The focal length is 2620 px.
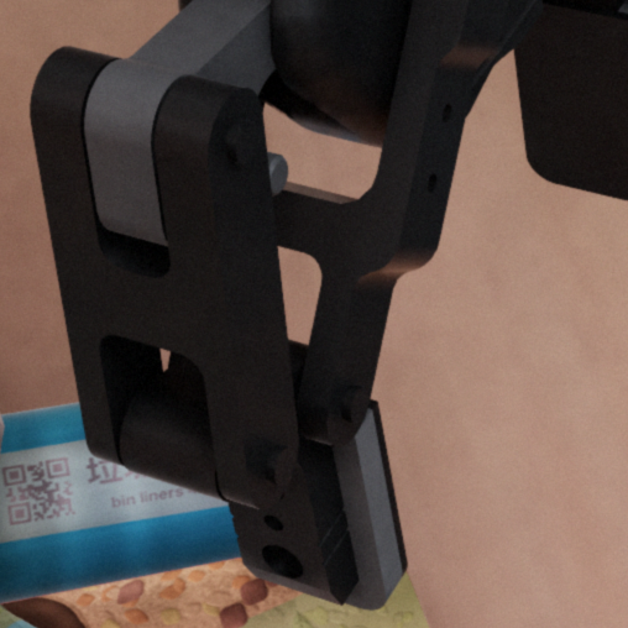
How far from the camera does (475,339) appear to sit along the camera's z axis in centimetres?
67.3

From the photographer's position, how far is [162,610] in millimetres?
575

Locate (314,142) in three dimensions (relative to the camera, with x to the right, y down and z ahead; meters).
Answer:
(0.000, -0.047, 0.715)

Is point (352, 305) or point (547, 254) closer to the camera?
point (352, 305)

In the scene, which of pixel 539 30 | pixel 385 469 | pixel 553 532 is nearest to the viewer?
pixel 385 469

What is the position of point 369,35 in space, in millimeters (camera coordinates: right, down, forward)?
(7, -34, 319)

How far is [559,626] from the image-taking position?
2.024 ft

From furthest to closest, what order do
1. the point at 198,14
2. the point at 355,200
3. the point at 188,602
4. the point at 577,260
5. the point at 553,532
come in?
the point at 577,260
the point at 553,532
the point at 188,602
the point at 355,200
the point at 198,14

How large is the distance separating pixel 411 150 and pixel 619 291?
0.367 m

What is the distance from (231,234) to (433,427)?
1.177ft

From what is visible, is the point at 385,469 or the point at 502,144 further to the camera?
the point at 502,144

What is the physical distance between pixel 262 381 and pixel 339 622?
268 mm

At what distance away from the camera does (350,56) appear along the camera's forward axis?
31.6cm

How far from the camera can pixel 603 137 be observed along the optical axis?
16.45 inches

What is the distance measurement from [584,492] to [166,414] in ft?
1.087

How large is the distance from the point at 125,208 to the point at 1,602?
0.307m

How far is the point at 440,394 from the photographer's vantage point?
66.0 centimetres

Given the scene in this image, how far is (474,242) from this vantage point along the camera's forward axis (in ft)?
2.278

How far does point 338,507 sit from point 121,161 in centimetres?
7.7

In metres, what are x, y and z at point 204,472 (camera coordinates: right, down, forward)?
(-0.013, 0.019, 0.321)

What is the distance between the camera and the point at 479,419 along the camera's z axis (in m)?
0.656

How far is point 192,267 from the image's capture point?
0.986 feet

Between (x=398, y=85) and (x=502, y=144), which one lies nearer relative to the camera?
(x=398, y=85)
